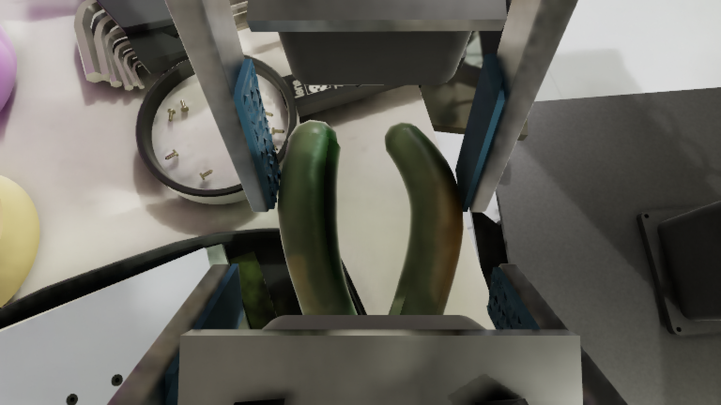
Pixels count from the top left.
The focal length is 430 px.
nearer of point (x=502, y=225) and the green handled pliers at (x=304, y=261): The green handled pliers at (x=304, y=261)
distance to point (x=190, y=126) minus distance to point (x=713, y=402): -334 mm
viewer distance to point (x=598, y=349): 586 mm
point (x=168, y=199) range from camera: 230 mm
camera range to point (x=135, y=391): 89 mm
